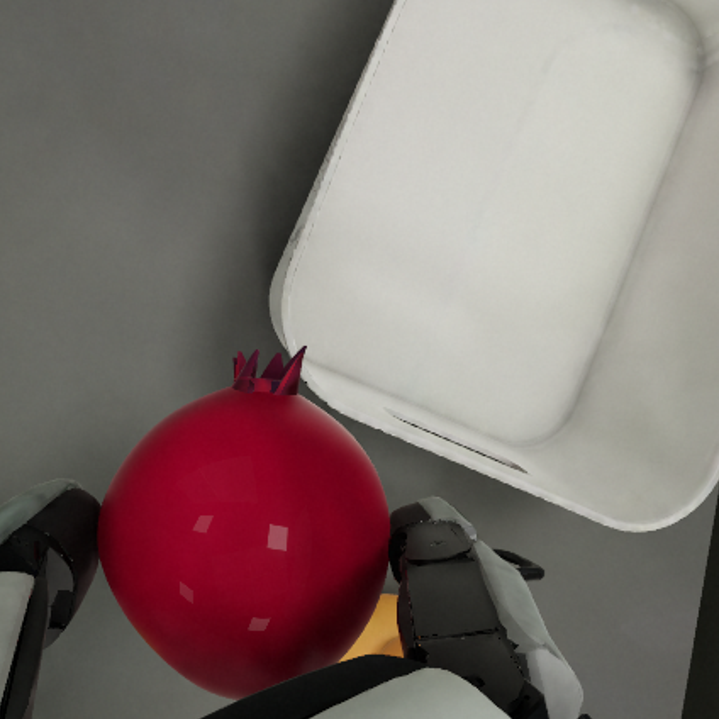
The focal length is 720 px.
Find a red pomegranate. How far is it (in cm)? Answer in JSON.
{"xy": [211, 579], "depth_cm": 15.9}
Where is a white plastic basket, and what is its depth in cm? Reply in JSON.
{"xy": [619, 92], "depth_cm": 39.1}
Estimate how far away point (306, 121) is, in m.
0.357
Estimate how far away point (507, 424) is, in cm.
37.8
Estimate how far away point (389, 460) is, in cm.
36.7
